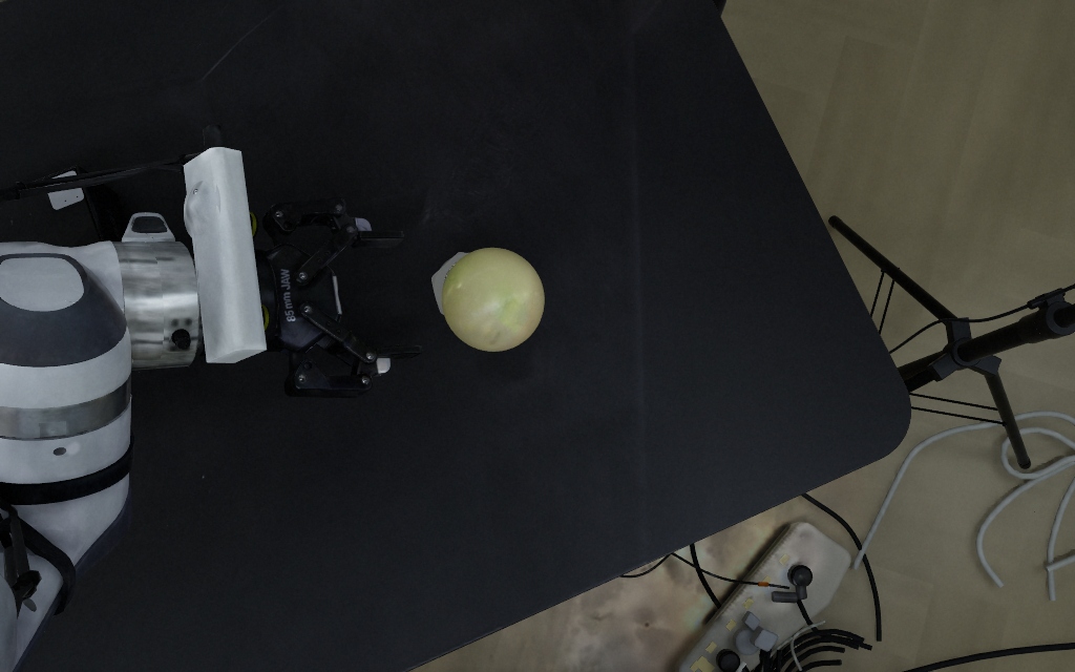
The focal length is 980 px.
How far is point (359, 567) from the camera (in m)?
0.81
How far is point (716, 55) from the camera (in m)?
0.89
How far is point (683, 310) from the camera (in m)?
0.85
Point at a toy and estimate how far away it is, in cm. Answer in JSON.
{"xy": [472, 284], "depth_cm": 66.6}
